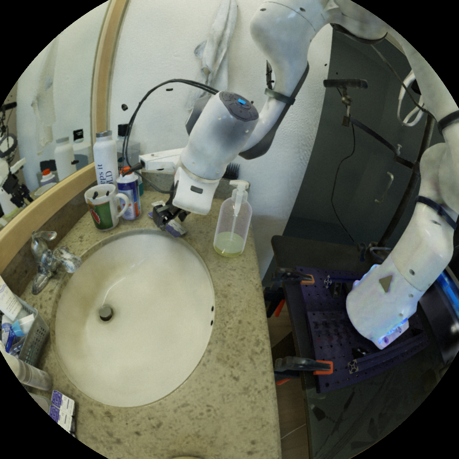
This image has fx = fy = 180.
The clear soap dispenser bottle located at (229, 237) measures 7.1 centimetres across.
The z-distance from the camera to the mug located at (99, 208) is 36.6 centimetres.
